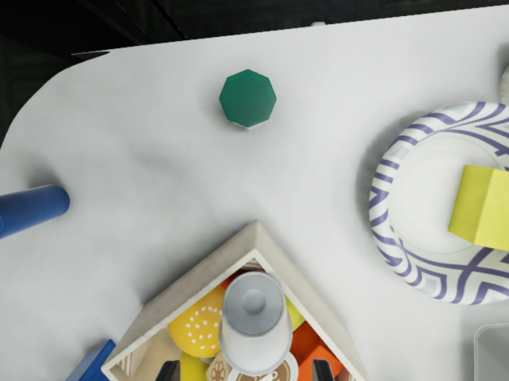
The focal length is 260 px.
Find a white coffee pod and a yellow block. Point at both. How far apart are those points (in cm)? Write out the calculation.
White coffee pod: at (268, 325), depth ≈ 14.2 cm
Yellow block: at (481, 212), depth ≈ 19.6 cm
Gap in the image plane ≈ 16.8 cm
Depth gap = 19.6 - 14.2 = 5.4 cm
Straight-line distance = sqrt(gap in the image plane^2 + depth gap^2) = sqrt(16.8^2 + 5.4^2) = 17.6 cm
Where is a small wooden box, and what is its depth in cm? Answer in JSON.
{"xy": [138, 349], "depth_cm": 18.5}
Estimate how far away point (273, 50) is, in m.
0.216
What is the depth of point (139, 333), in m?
0.174
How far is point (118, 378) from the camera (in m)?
0.171
